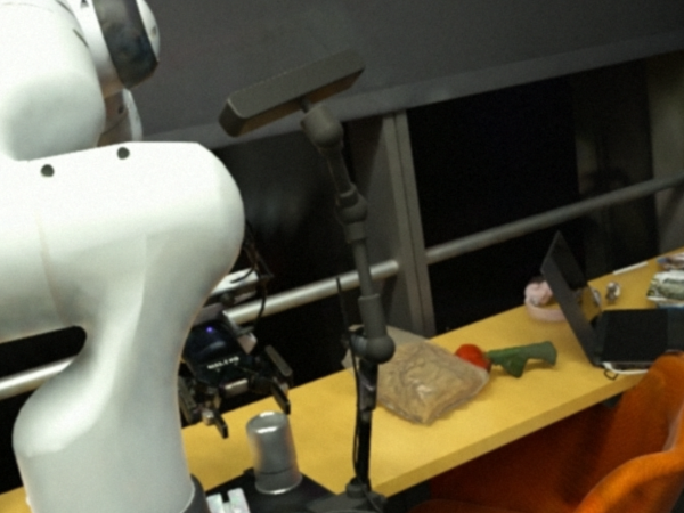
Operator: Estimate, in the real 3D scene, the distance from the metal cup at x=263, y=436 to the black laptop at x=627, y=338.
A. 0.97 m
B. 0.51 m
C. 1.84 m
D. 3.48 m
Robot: A
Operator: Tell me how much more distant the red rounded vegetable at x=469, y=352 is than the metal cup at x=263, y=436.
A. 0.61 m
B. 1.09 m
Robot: A
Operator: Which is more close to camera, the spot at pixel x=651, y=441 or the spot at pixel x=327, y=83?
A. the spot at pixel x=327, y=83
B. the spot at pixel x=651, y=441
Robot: A
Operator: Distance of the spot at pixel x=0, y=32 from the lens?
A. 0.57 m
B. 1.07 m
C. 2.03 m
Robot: A
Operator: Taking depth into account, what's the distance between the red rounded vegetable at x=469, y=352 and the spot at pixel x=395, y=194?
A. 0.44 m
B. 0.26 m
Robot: A
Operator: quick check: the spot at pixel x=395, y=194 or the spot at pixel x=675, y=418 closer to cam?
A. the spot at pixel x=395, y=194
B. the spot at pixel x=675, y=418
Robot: B
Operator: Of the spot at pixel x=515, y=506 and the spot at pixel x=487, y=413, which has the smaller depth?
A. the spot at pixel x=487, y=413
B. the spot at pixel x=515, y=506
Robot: A
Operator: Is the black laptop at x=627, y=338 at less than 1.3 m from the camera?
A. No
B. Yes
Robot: A
